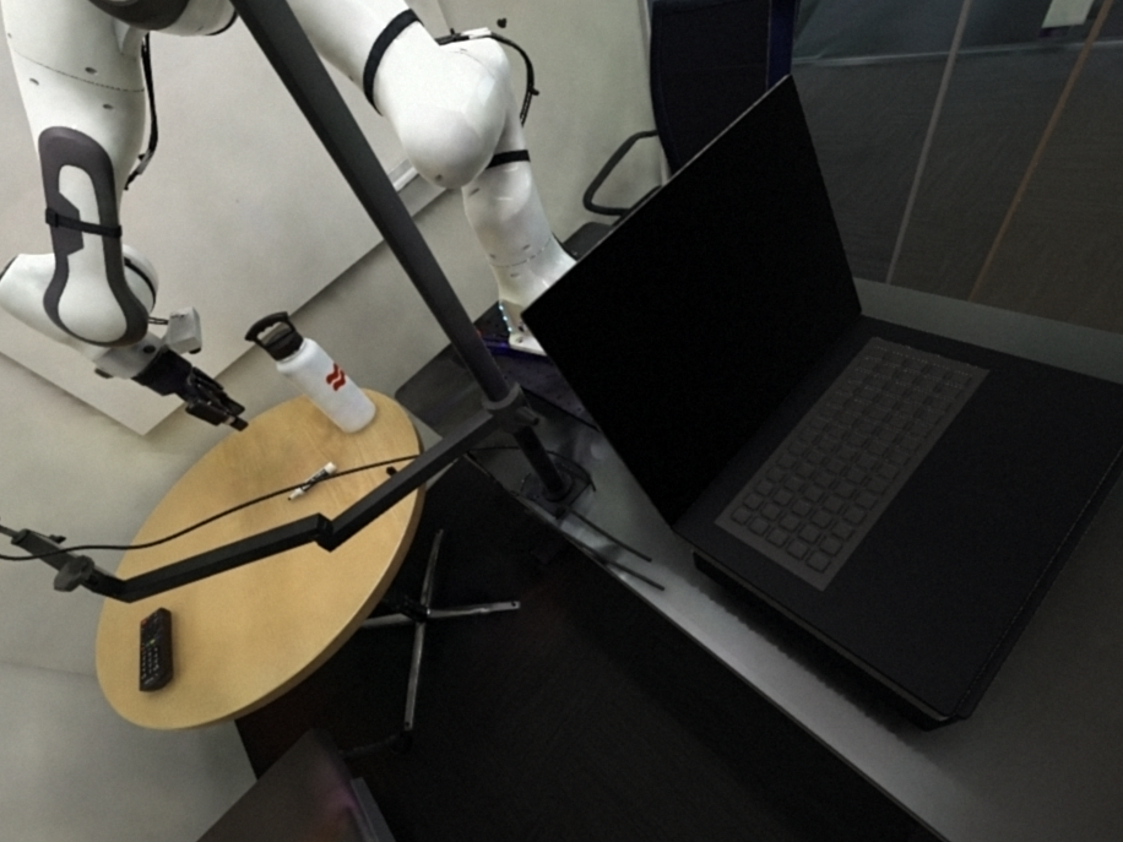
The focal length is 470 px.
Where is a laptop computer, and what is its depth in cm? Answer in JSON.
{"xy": [806, 493], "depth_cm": 44.6}
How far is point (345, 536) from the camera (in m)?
0.505
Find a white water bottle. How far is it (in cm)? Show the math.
Position in the image: (327, 395)
Endpoints: (293, 353), (366, 426)
Size in pixels = √((366 - 293)² + (426 - 353)²) = 103 px
Physical size ≈ 21.4 cm
Depth = focal length × physical size / size in pixels = 470 × 21.4 / 103 = 97.7 cm
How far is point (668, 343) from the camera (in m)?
0.420
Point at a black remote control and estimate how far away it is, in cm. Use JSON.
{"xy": [155, 624], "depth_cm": 87.1}
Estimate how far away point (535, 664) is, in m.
1.332
